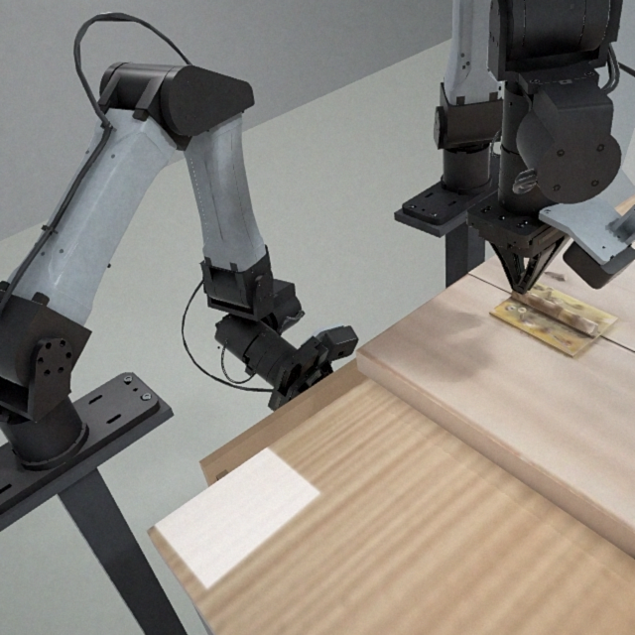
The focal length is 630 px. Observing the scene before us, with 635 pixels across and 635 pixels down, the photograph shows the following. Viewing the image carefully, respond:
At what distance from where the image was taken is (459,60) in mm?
726

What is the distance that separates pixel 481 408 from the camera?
567mm

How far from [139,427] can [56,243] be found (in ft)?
0.623

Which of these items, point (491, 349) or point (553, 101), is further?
point (491, 349)

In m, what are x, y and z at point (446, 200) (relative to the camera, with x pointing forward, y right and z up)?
(0.854, 0.174, 0.157)

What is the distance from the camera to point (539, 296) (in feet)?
2.211

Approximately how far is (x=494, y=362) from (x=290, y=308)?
0.332 m

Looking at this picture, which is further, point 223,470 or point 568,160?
point 223,470

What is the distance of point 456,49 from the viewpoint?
724 millimetres

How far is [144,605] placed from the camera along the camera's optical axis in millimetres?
748

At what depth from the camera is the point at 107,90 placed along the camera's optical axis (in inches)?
23.39

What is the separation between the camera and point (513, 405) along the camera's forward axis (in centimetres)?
56.5

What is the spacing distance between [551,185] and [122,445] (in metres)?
0.441

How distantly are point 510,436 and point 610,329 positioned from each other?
0.572 ft

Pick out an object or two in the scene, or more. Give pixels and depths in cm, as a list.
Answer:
- wooden board [444, 362]: 61.9 cm
- brass hinge [565, 318]: 62.8 cm

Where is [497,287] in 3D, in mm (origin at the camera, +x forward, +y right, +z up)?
(701, 199, 33)

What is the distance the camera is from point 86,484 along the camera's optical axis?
2.031 ft

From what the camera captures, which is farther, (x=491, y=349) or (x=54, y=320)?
(x=491, y=349)
